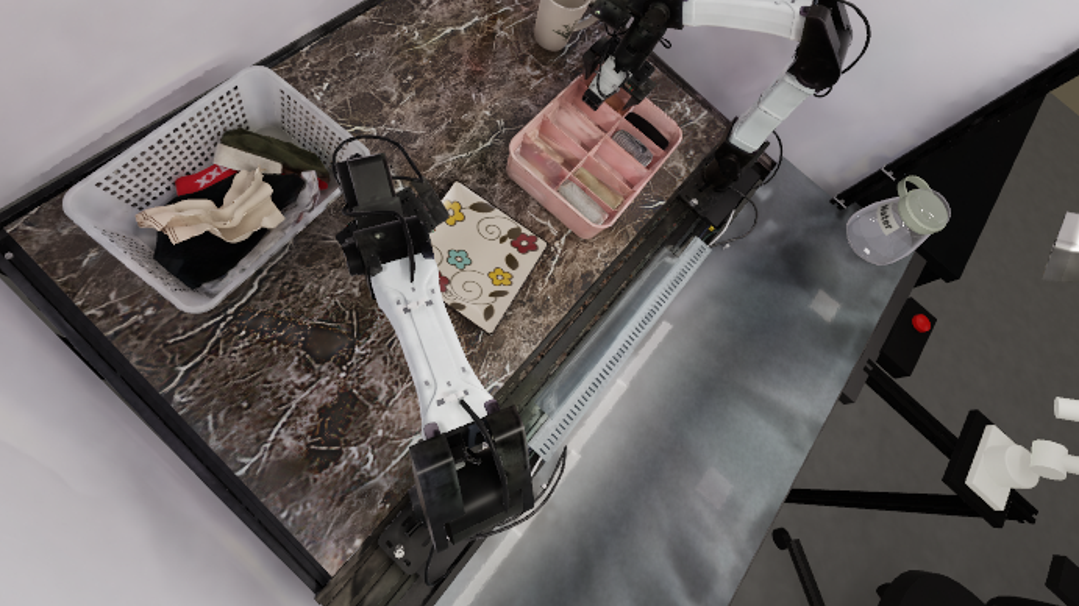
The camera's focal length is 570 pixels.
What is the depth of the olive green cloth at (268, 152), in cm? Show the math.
True size ≈ 16.5 cm
Edges: (217, 145), (321, 161)
Size in pixels = √((321 − 217)² + (161 − 145)²) = 105 px
Depth = focal length × true size ÷ size in pixels = 570 × 16.5 ÷ 105 = 89.6 cm
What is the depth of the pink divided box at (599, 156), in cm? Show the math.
True size ≈ 24.1 cm
Edges: (543, 107), (639, 190)
Size in pixels = √((639 − 543)² + (190 − 107)²) = 127 px
Depth = focal length × true size ÷ size in pixels = 570 × 24.1 ÷ 127 = 108.2 cm
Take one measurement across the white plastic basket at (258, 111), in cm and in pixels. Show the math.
True size ≈ 35.3 cm
Edges: (125, 263), (309, 100)
Size in pixels = √((309 − 125)² + (263 − 100)²) = 246 px
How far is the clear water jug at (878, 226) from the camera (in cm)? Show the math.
True size ≈ 12.5 cm
Edges: (862, 207), (903, 256)
Size in pixels = √((903 − 862)² + (256 − 207)²) = 64 px
Depth = focal length × true size ÷ size in pixels = 570 × 12.5 ÷ 64 = 111.3 cm
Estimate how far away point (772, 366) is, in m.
1.067
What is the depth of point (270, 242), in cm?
88.9
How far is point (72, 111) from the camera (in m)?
0.847
